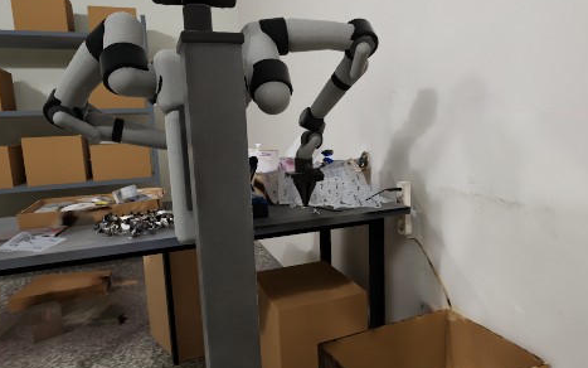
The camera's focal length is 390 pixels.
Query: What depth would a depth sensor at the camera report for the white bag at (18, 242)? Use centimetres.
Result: I'd say 104.9cm.
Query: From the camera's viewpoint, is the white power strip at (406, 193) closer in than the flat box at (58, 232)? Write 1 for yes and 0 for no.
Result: 0
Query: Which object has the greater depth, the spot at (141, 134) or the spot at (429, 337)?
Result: The spot at (429, 337) is deeper.
